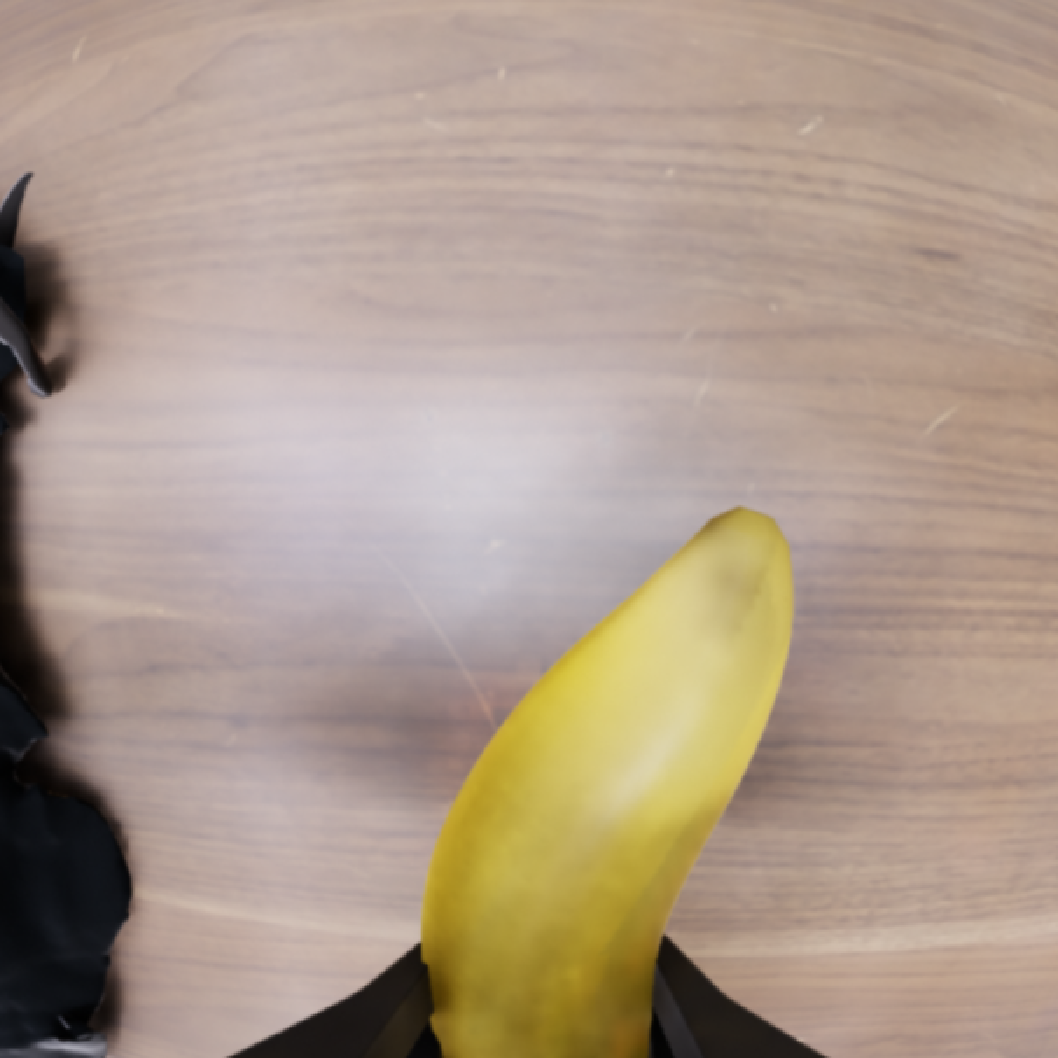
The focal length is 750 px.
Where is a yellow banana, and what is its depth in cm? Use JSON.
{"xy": [588, 766], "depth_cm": 9.1}
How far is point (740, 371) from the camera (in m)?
0.18
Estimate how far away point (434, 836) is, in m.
0.22
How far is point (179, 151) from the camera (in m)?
0.16
